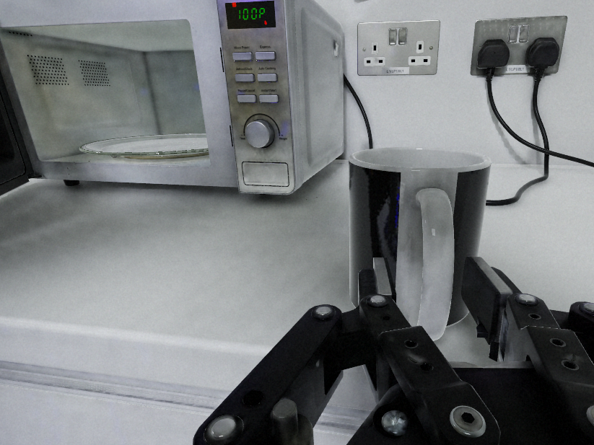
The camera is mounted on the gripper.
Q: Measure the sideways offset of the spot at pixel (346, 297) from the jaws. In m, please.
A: Left: 0.037 m.
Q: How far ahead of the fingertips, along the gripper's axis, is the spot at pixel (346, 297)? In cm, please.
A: 6.4 cm.
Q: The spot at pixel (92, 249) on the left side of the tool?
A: Yep.
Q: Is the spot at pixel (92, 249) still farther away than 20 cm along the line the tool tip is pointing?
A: Nope.
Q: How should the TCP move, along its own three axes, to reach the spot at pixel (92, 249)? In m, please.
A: Left: 0.266 m, down: 0.045 m, forward: 0.146 m.
